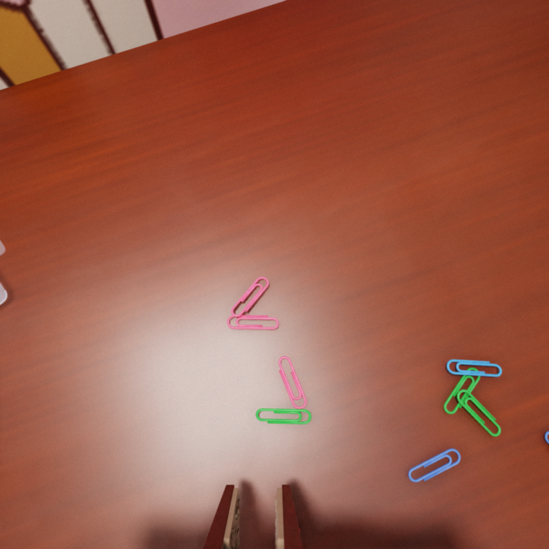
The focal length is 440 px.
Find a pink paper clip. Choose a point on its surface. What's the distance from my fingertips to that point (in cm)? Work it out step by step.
Where the fingertips would meet: at (257, 513), depth ≈ 18.8 cm
Pink paper clip: at (248, 290), depth ≈ 23.9 cm
Ahead = object depth - fingertip depth = 23.9 - 18.8 = 5.1 cm
Right of the fingertips ≈ -0.7 cm
Down from the fingertips ≈ -9.4 cm
Straight-line distance = sqrt(ahead^2 + right^2 + down^2) = sqrt(5.1^2 + (-0.7)^2 + (-9.4)^2) = 10.7 cm
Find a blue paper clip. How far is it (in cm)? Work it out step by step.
Location: (424, 463)
Edges: (409, 479), (459, 453)
Apparent span = sqrt((459 - 409)^2 + (479 - 453)^2) = 56 px
True span ≈ 2.8 cm
Depth = focal length * true span / apparent span = 440 * 2.8 / 56 = 22.0 cm
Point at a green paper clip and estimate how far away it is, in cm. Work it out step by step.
Location: (289, 410)
Edges: (255, 415), (311, 416)
Apparent span = sqrt((311 - 255)^2 + (416 - 415)^2) = 56 px
True span ≈ 2.8 cm
Depth = focal length * true span / apparent span = 440 * 2.8 / 56 = 22.0 cm
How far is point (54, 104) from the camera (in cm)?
28.0
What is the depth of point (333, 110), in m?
0.275
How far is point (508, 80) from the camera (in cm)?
28.0
